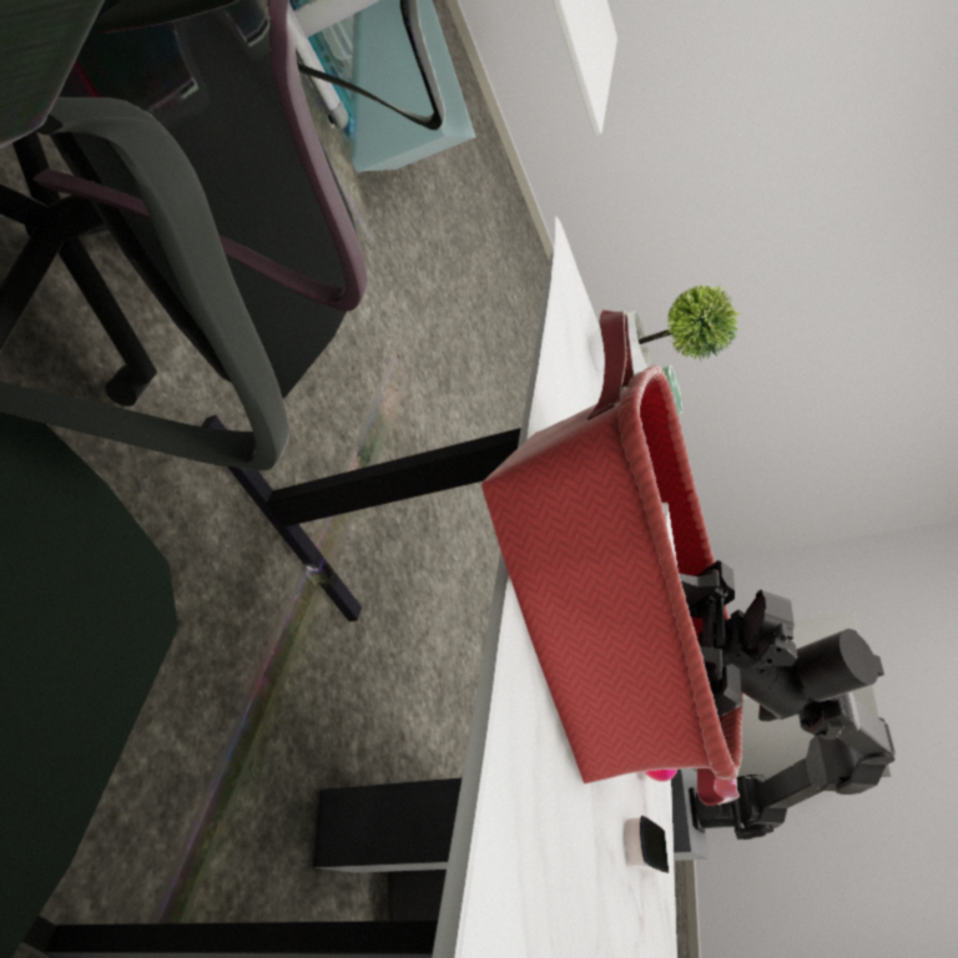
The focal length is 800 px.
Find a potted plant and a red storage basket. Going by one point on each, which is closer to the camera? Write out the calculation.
Potted plant: pixel (702, 333), depth ≈ 128.9 cm
Red storage basket: pixel (631, 614), depth ≈ 73.9 cm
Comparison: 73.9 < 128.9
Closer: red storage basket
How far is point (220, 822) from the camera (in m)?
1.330
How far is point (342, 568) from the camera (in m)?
1.835
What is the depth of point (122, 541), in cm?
72.7
